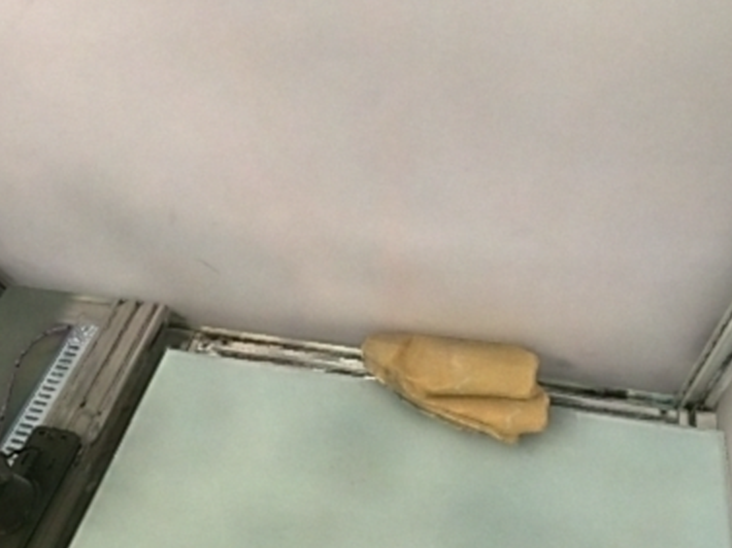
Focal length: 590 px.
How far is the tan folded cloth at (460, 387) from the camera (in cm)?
70.3
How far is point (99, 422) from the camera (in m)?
0.773
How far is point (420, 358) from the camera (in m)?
0.723
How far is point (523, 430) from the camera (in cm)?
65.5
